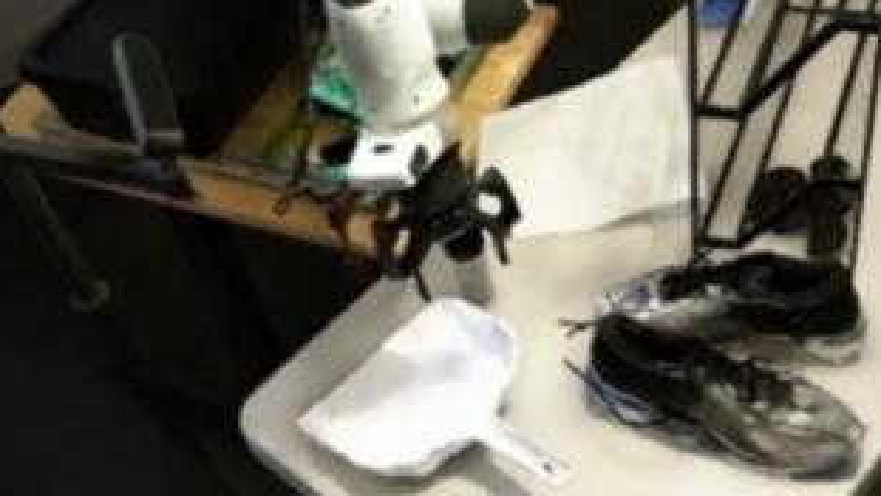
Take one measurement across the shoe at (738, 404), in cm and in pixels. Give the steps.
Actual size ≈ 27.8 cm
Edges: (589, 350), (857, 448)
Apparent size = √((857 − 589)² + (448 − 350)²) = 285 px
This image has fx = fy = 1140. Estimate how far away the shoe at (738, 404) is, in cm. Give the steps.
Distance from the camera = focal length × actual size / apparent size = 1140 × 27.8 / 285 = 111.2 cm
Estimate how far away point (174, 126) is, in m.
1.015
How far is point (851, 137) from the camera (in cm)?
145.3
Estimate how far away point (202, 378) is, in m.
2.453
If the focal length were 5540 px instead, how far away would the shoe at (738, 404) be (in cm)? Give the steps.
Distance from the camera = focal length × actual size / apparent size = 5540 × 27.8 / 285 = 540.4 cm
